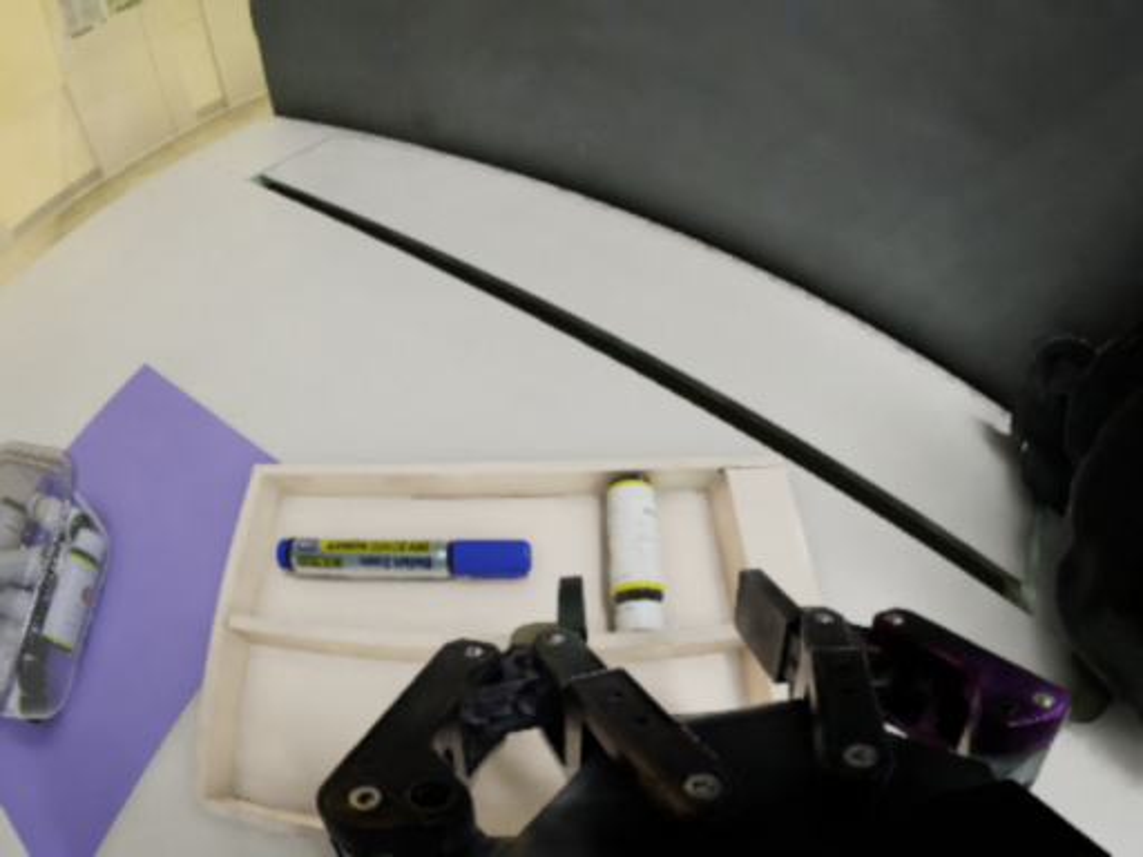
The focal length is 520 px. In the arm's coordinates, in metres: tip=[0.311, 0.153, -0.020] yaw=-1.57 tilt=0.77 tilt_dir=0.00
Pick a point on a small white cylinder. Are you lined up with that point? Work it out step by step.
Small white cylinder: at (630, 527)
Spot straight below the gripper: (637, 639)
Error right in the image: about 0.001 m
Error up in the image: about 0.053 m
Image right, in the arm's axes = (cos(yaw), sin(yaw)) = (cos(-1.57), sin(-1.57)) = (0.001, -1.000)
Image up, in the arm's axes = (-sin(yaw), cos(yaw)) = (1.000, 0.001)
Move = error right * image right + error up * image up = 0.001 * (0.001, -1.000) + 0.053 * (1.000, 0.001) = (0.053, -0.001) m
Goal = tip + move = (0.311, 0.153) + (0.053, -0.001) = (0.364, 0.152) m
Distance to move = sqrt(0.053^2 + (-0.001)^2) = 0.053 m
Lined up (within 0.02 m)? 0.053 >= 0.02, so no
